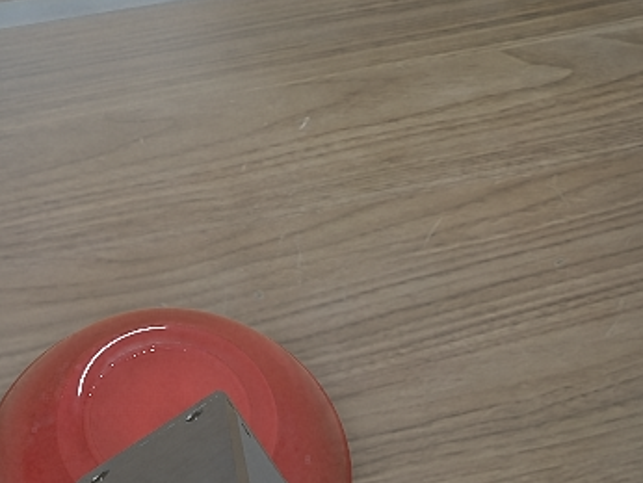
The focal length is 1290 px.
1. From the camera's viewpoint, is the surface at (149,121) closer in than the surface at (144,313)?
no
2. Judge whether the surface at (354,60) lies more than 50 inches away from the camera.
no
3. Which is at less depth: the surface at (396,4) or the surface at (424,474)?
The surface at (424,474) is the nearer one.
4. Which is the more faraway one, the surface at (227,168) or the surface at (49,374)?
The surface at (227,168) is the farther one.
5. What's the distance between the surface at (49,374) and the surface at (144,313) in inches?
Close to 1.9 inches.
